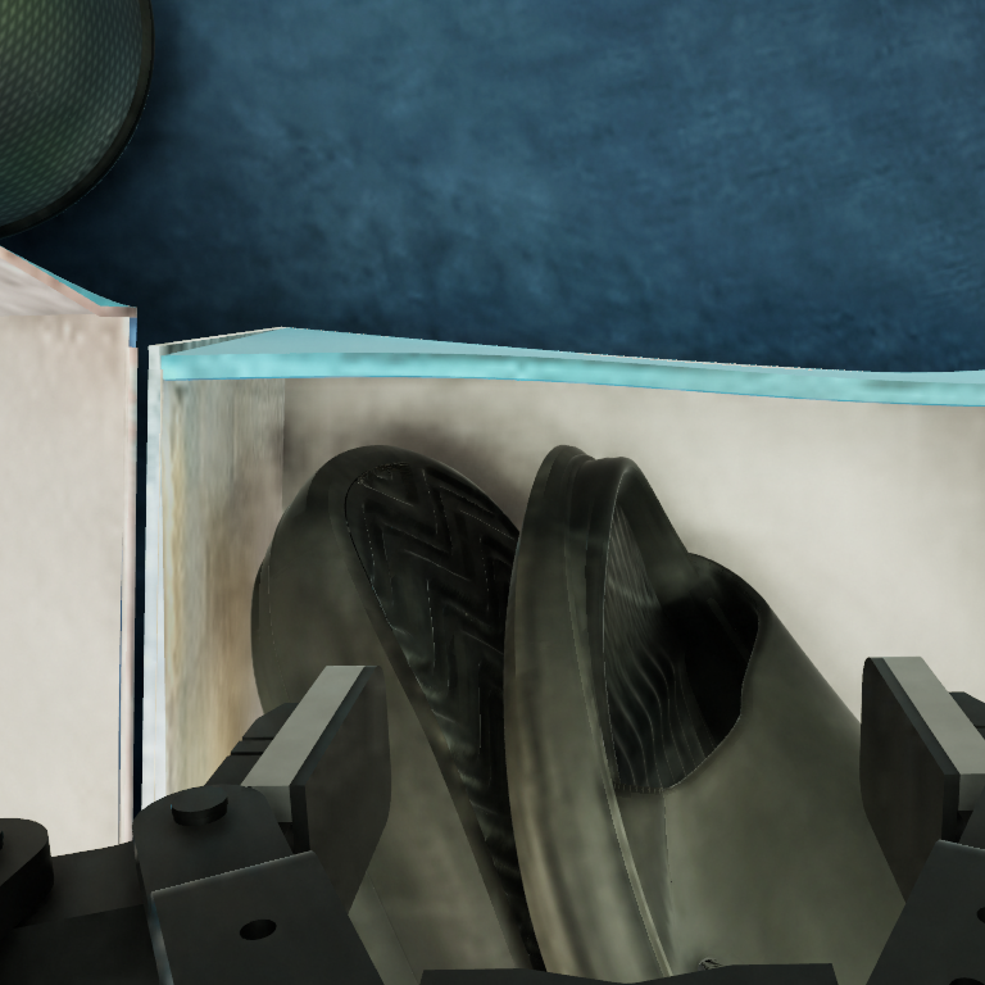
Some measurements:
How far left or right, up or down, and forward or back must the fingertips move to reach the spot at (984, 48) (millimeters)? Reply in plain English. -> 91 mm right, 112 mm up and 160 mm forward in the gripper frame.
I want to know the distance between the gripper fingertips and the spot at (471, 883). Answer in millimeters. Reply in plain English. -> About 55 mm from the spot at (471, 883).
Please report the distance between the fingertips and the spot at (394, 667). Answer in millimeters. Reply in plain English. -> That's about 52 mm.
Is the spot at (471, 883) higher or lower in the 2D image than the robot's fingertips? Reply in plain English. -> In the 2D image, the spot at (471, 883) appears lower than the robot's fingertips.
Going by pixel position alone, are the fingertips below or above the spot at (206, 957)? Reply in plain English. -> The fingertips appear above the spot at (206, 957) in the photo.
